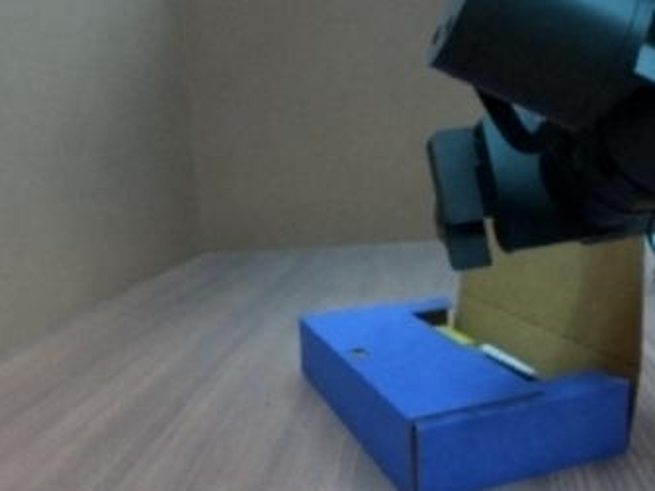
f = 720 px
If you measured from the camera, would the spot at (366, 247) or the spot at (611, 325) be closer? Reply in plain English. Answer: Of the spot at (366, 247) and the spot at (611, 325), the lower depth value goes to the spot at (611, 325).
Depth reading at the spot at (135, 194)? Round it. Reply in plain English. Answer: The camera is separated from the spot at (135, 194) by 45 inches.
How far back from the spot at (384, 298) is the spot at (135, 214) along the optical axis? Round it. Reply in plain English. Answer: The camera's distance to the spot at (135, 214) is greater than its distance to the spot at (384, 298) by 8 inches.
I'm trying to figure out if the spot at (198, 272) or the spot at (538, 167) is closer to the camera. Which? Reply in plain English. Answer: The nearer to the camera, of the spot at (198, 272) and the spot at (538, 167), is the spot at (538, 167).
